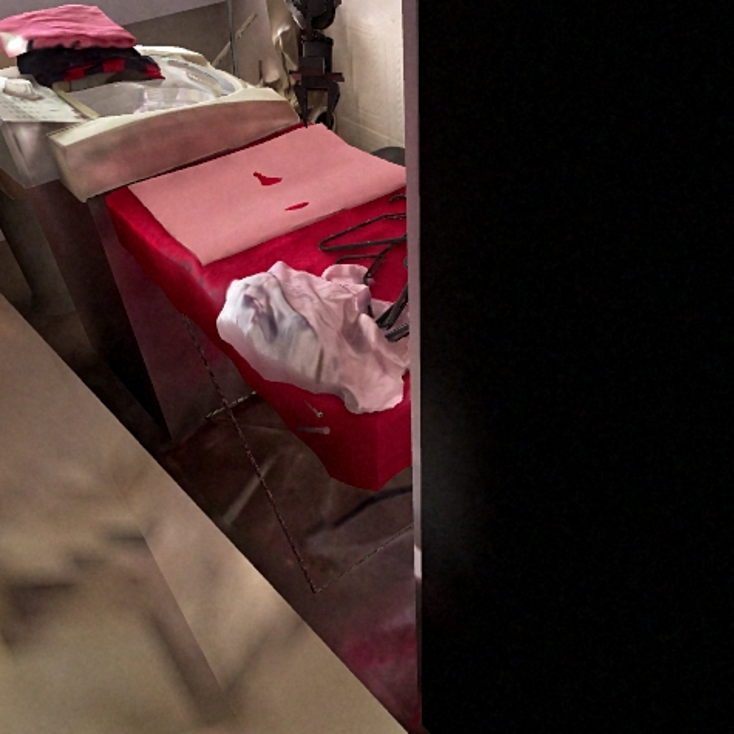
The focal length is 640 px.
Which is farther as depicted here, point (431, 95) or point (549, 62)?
point (431, 95)

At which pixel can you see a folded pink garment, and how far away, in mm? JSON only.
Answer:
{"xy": [20, 30], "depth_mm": 1552}

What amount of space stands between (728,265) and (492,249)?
0.589 ft

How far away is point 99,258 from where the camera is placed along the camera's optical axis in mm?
1565

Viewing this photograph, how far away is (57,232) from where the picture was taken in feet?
5.923

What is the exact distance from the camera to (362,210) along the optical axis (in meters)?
1.282

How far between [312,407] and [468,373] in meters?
0.428

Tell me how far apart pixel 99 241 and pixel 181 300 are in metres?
0.333

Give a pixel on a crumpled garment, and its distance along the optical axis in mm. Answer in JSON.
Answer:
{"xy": [305, 317], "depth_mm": 980}

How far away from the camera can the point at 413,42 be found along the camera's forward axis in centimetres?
44.3

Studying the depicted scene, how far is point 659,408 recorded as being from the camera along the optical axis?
1.473 feet

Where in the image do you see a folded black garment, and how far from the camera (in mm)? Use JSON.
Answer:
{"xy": [25, 59], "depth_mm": 1560}

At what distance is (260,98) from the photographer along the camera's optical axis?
61.95 inches

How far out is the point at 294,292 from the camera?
1.015 m

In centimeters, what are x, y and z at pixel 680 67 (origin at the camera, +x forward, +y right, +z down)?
(31.4, 16.3, -15.6)

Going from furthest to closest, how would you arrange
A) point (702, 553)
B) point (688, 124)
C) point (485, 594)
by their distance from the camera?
point (485, 594) > point (702, 553) > point (688, 124)

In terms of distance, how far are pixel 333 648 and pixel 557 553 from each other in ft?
3.324

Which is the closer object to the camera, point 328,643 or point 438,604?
point 438,604

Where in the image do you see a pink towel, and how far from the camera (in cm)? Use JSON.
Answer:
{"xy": [231, 198], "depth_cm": 135.8}

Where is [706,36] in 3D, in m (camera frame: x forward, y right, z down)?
(0.297, 0.168, -0.164)

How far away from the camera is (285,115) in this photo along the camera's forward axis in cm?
160.8
